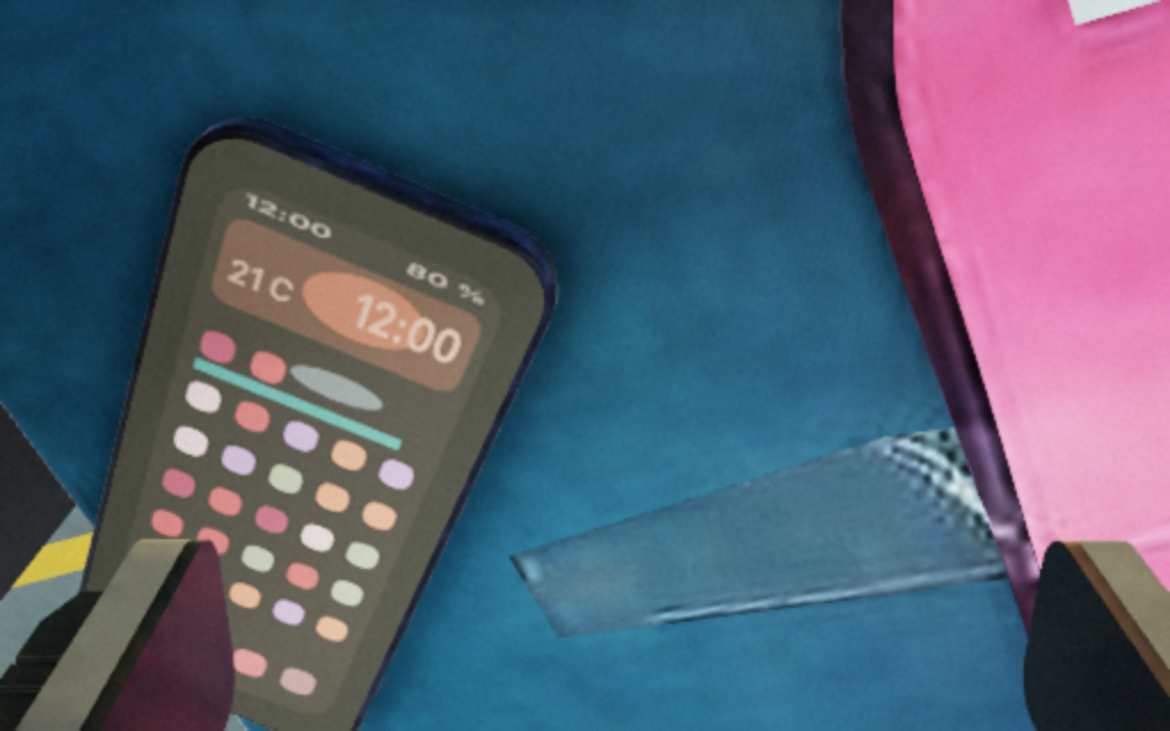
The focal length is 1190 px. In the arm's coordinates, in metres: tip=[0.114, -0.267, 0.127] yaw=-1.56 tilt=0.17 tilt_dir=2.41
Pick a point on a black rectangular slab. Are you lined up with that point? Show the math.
Black rectangular slab: at (337, 298)
Going straight down, the gripper lands at: (683, 153)
Gap right in the image ≈ -0.073 m
Gap up in the image ≈ -0.032 m
Image right, in the arm's axes = (cos(yaw), sin(yaw)) = (cos(-1.56), sin(-1.56)) = (0.011, -1.000)
Image up, in the arm's axes = (-sin(yaw), cos(yaw)) = (1.000, 0.011)
Move = gap right * image right + gap up * image up = -0.073 * (0.011, -1.000) + (-0.032) * (1.000, 0.011) = (-0.033, 0.073) m
New position = tip + move = (0.114, -0.267) + (-0.033, 0.073) = (0.081, -0.194) m
Distance to move = sqrt((-0.033)^2 + 0.073^2) = 0.080 m
Lined up (within 0.02 m)? 0.080 >= 0.02, so no
